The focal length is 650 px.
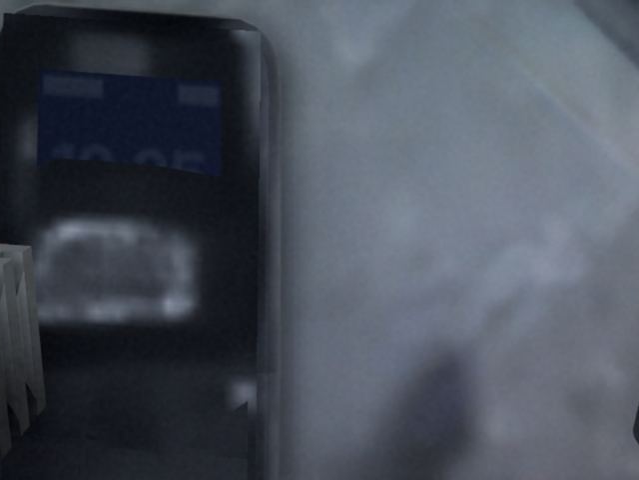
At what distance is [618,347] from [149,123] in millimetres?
92

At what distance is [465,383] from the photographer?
0.385ft

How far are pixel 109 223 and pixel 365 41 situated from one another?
56mm

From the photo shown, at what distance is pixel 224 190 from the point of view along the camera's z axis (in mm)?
105

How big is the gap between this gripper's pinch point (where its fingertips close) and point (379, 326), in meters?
0.045

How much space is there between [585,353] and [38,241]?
9.7 centimetres

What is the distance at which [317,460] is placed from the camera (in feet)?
0.386

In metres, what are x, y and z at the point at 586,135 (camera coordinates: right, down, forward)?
(0.050, -0.019, 0.118)

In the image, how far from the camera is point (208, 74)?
0.344ft

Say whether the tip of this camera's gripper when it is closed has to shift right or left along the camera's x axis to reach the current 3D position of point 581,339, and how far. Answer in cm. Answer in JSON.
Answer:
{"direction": "right", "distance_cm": 4.5}

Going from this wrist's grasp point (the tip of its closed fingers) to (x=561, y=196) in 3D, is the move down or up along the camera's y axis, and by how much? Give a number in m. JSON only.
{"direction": "up", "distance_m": 0.020}

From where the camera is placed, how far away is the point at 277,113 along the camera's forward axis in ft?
0.351

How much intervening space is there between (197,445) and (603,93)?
0.095 meters

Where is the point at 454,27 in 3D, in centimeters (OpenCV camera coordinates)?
(2.5, -3.9, 11.9)

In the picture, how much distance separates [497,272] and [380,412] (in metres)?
0.033

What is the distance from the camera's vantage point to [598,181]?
0.387 ft

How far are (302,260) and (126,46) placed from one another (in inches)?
1.83

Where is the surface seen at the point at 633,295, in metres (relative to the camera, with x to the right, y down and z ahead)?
(0.058, 0.010, 0.117)

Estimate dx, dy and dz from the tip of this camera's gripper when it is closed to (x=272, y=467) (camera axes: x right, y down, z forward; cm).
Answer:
(-1.1, 2.5, 3.3)

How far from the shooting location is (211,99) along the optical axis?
105 millimetres

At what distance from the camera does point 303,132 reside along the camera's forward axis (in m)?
0.119

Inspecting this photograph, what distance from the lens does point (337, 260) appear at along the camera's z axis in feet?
0.389
